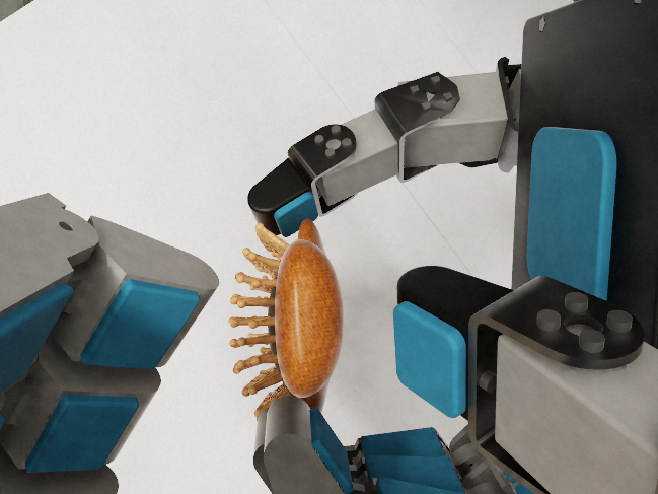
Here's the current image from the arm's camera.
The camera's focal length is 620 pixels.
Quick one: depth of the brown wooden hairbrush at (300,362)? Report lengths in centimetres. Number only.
11
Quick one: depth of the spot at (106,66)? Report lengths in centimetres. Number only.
44
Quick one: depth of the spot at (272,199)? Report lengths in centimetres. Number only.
25
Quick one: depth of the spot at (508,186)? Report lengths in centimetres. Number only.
44
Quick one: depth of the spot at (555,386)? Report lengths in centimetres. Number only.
11
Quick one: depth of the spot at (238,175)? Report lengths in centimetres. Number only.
43
